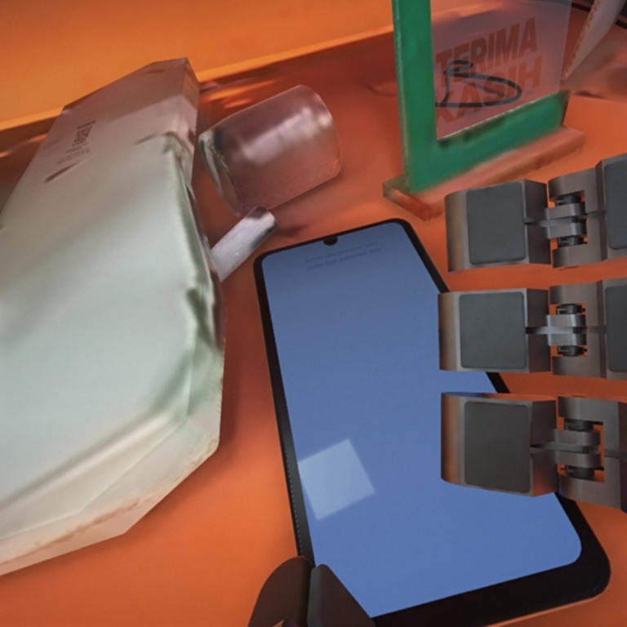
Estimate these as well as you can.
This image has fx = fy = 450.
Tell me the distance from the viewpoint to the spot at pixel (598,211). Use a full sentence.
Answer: Measured from the camera, the spot at pixel (598,211) is 12.5 cm away.
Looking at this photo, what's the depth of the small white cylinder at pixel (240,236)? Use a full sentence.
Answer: The depth of the small white cylinder at pixel (240,236) is 22.9 cm.
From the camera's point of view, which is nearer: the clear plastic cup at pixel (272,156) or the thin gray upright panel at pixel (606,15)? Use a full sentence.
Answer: Between the clear plastic cup at pixel (272,156) and the thin gray upright panel at pixel (606,15), the one more in the foreground is the clear plastic cup.
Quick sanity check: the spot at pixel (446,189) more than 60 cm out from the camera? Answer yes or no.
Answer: no
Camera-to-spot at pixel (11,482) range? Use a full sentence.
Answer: From where the picture was taken, the spot at pixel (11,482) is about 13.8 cm away.
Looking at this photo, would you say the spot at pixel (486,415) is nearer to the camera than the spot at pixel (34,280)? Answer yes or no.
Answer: yes
